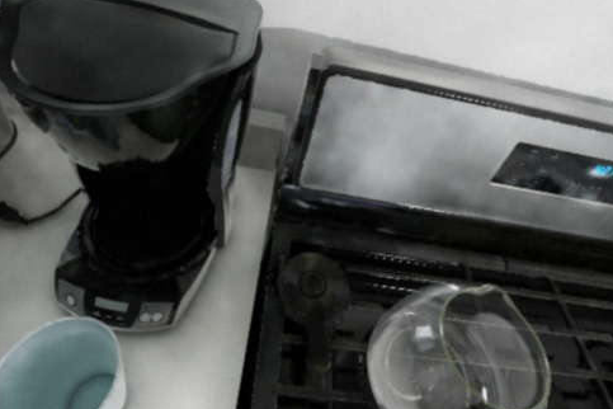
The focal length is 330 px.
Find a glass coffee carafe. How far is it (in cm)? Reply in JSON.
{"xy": [449, 404], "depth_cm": 27.5}
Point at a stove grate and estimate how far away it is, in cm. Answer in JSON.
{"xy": [269, 347], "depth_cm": 38.2}
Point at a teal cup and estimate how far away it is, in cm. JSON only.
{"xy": [57, 363], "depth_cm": 30.7}
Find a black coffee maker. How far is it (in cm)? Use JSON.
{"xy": [158, 102], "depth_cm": 22.5}
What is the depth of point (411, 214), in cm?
51.2
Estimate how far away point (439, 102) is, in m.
0.364
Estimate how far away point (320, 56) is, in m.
0.379
